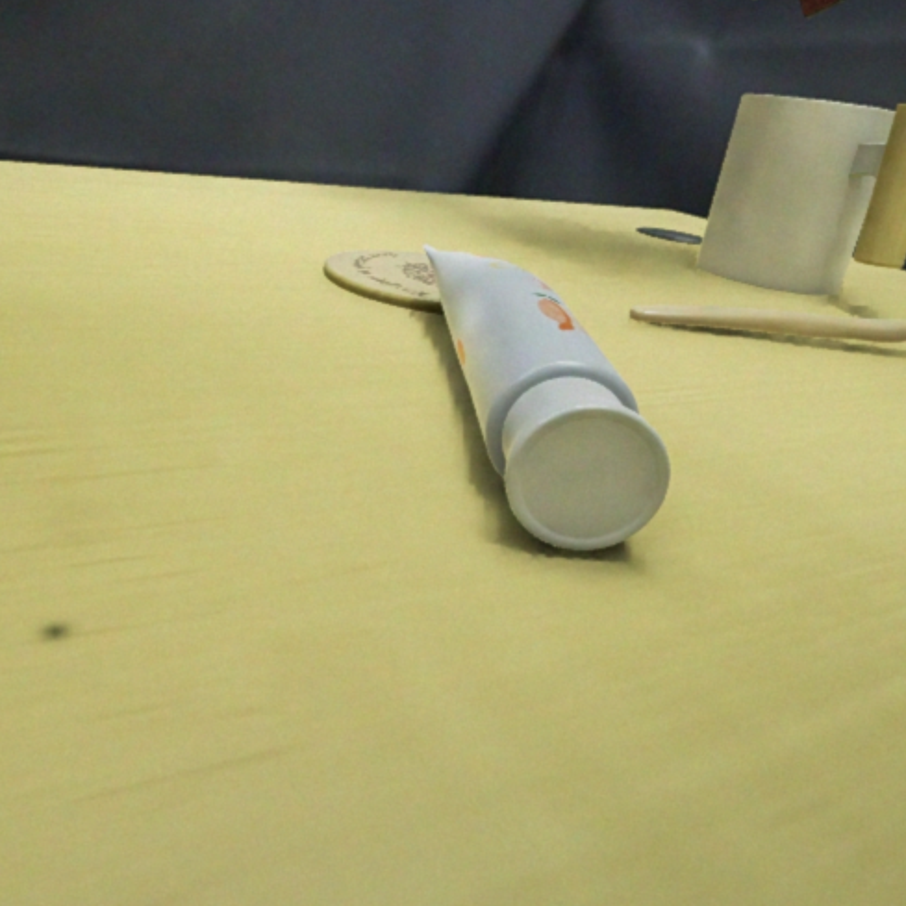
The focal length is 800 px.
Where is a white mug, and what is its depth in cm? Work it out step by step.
Pixel: (792, 236)
Edges: (793, 292), (845, 104)
Span in the image = sqrt((845 - 793)**2 + (292 - 104)**2) = 195 px
Real span ~ 10.4 cm
Distance from the camera = focal length * real span / span in the image = 800 * 10.4 / 195 = 42.7 cm
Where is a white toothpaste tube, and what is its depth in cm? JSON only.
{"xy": [508, 336], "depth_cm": 19.3}
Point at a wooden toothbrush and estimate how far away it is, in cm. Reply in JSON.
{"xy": [884, 332], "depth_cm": 34.7}
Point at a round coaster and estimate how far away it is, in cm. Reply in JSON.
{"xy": [401, 271], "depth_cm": 36.0}
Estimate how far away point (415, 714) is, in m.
0.113
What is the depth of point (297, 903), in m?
0.085
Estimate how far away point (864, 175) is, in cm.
43.5
